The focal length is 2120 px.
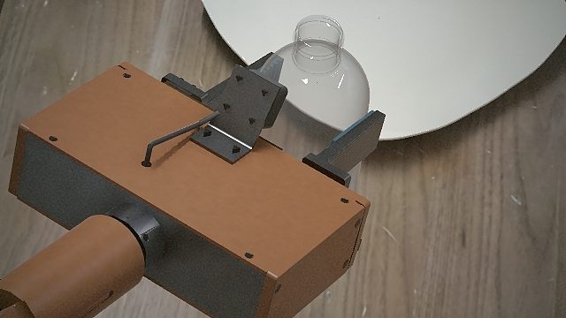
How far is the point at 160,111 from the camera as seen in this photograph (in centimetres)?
108.1

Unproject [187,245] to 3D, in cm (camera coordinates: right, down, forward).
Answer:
(-4.6, 4.1, 101.7)

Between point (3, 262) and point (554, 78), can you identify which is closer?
point (3, 262)

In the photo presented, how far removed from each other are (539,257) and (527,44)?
6.64 inches

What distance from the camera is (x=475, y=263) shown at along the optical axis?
52.38 inches

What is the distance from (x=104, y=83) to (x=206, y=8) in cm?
34.6

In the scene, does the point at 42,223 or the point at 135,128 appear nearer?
the point at 135,128

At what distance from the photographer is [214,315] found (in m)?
1.026

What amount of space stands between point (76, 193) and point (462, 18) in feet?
1.584

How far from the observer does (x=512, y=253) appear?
1.337 metres

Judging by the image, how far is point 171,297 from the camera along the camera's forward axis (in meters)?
1.301

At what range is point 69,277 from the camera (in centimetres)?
96.9

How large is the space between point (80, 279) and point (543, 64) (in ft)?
1.836

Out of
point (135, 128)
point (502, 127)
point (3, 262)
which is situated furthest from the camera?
point (502, 127)

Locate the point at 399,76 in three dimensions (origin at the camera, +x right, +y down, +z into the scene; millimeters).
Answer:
(78, -55, 1418)

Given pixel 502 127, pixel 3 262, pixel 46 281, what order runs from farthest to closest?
pixel 502 127, pixel 3 262, pixel 46 281

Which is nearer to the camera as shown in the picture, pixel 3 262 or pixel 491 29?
pixel 3 262

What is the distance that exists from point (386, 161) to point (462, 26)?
0.423 ft

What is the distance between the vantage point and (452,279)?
4.335 feet

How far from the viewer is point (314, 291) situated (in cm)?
104.8

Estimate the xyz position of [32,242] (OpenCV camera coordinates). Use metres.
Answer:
(-0.157, 0.052, 1.323)

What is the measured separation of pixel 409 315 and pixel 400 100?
0.547 ft

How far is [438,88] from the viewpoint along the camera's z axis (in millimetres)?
1409
